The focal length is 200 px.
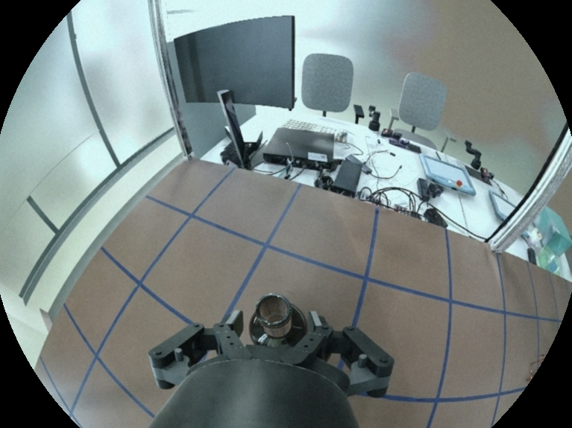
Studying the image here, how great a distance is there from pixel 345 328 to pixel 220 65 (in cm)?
70.6

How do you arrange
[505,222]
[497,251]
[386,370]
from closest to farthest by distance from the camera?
[386,370] < [505,222] < [497,251]

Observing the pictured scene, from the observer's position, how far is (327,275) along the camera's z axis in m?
0.422

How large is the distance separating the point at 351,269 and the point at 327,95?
5.648ft

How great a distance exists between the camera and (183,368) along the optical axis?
0.081 meters

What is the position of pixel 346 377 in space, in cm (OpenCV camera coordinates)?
(2.9, 8.0, 7.4)

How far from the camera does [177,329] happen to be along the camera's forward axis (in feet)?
1.091

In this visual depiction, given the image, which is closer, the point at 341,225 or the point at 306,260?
the point at 306,260

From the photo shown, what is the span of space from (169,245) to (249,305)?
268mm

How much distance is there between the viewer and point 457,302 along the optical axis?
1.130ft

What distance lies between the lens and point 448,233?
48.3cm

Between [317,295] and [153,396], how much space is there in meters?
0.416

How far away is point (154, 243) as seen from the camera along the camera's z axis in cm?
47.0

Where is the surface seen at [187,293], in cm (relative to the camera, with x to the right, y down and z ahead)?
(-21.5, 17.4, 38.8)

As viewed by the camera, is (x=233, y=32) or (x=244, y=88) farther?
(x=244, y=88)

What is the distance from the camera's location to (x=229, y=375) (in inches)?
1.86

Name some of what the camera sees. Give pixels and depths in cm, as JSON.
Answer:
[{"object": "power brick", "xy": [350, 170], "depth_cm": 74.6}, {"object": "teach pendant", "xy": [441, 176], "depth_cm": 74.4}]

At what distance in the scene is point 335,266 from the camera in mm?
435
